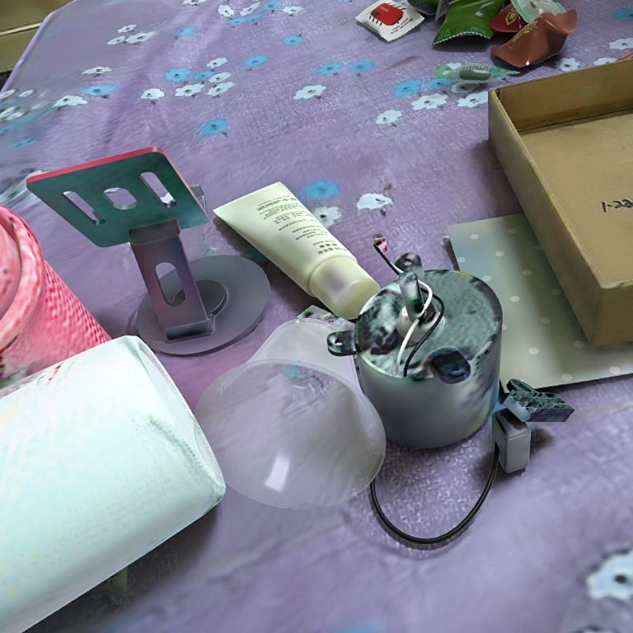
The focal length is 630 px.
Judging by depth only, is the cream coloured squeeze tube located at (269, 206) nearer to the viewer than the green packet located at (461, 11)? Yes
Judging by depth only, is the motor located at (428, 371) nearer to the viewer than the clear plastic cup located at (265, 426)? Yes
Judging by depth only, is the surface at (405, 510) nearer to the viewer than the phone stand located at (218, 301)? Yes
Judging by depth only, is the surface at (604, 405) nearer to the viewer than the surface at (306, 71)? Yes
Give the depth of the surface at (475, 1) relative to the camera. 550 mm
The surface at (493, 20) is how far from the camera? 534 mm
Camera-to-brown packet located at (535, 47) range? 481 mm
